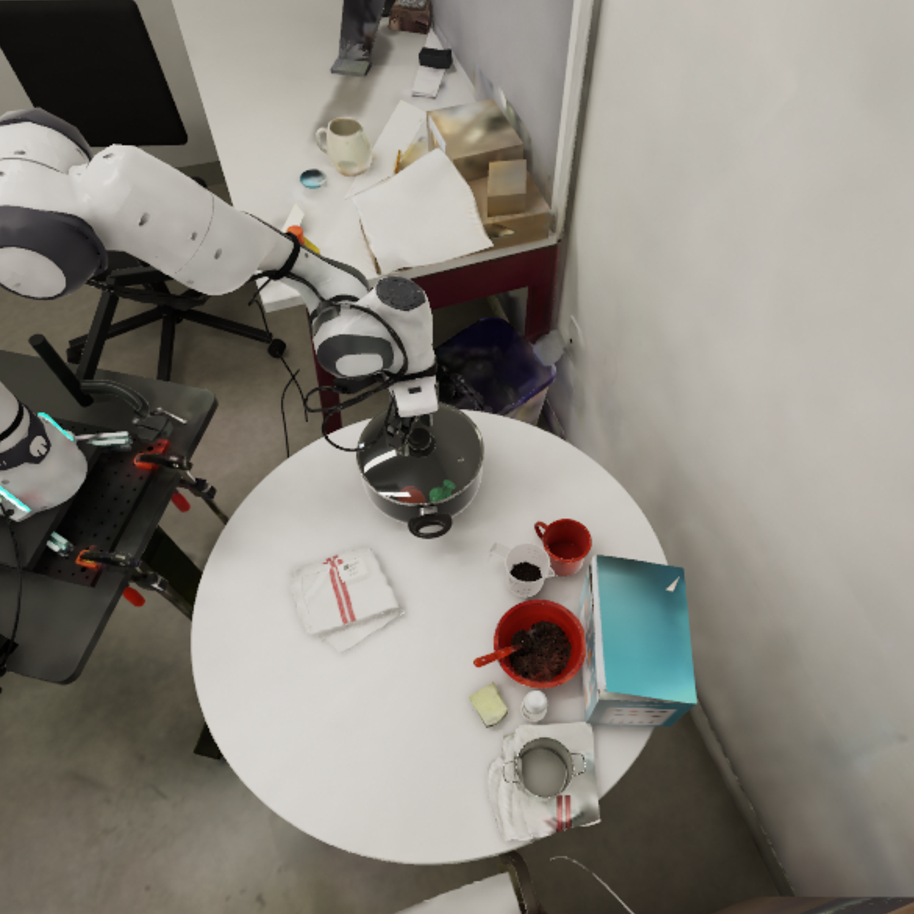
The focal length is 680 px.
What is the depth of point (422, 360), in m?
1.038
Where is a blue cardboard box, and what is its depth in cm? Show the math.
Position in the image: (641, 613)
Edges: (632, 559), (641, 726)
Apparent span = √((641 - 632)² + (726 - 559)²) = 167 px
Real span ≈ 28.7 cm
Distance = focal length × real span / apparent span = 680 × 28.7 / 167 = 116.9 cm
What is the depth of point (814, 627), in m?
1.272
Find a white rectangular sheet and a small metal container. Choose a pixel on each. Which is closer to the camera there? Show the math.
White rectangular sheet: at (453, 225), depth ≈ 161.2 cm
Small metal container: at (546, 764), depth ≈ 114.0 cm
Comparison: 114.0 < 161.2
Answer: small metal container
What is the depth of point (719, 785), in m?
1.859
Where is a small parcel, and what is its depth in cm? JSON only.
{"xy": [503, 186], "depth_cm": 162.0}
